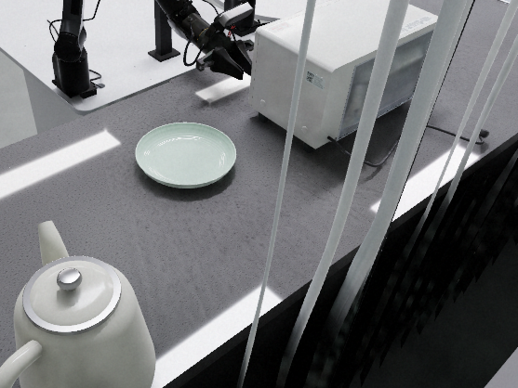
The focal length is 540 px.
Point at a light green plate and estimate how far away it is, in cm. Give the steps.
Location: (203, 166)
Opposite edges: (136, 155), (236, 155)
Size in pixels = 236 − 136 = 100 px
Physical size ≈ 19.4 cm
Depth = focal length × physical size / size in pixels = 540 × 19.4 / 100 = 104.8 cm
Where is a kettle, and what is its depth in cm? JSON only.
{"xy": [77, 323], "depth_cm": 56.6}
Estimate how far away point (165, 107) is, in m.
1.198
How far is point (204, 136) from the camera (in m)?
1.111
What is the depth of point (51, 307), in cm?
57.3
